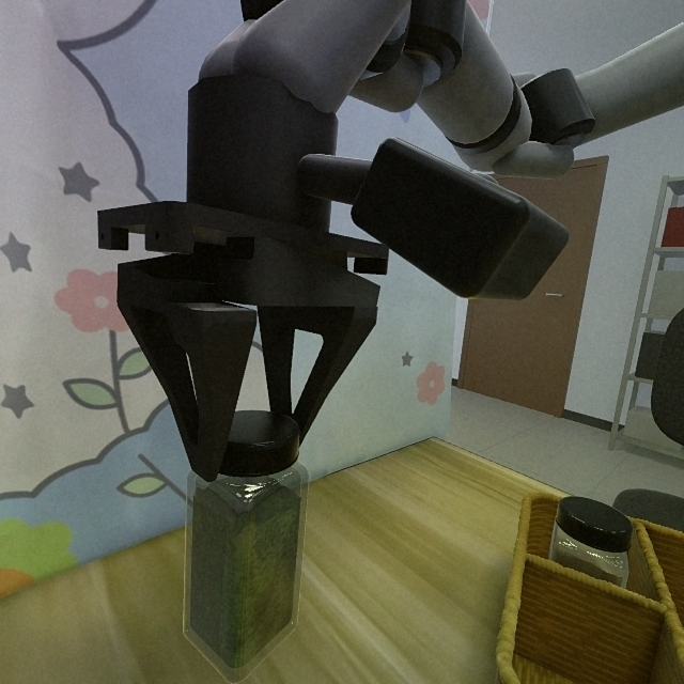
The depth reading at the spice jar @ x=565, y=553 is 0.249 m.
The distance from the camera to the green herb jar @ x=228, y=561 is 0.154 m.
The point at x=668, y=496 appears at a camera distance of 1.054 m.
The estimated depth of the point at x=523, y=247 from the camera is 0.081 m.
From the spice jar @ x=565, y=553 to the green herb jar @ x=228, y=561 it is 0.220 m.
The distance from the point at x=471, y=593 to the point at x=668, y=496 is 1.100 m.
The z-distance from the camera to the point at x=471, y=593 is 0.322 m.
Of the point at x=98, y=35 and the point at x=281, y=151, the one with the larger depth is the point at x=98, y=35.
